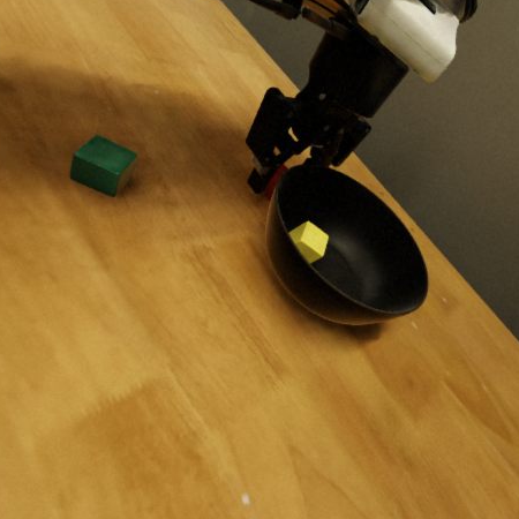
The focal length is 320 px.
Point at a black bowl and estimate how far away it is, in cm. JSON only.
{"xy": [369, 268], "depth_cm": 36.7}
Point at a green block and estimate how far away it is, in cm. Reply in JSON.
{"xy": [103, 171], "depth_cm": 24.2}
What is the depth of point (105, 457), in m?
0.165
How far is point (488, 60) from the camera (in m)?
0.475
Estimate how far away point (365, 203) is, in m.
0.367
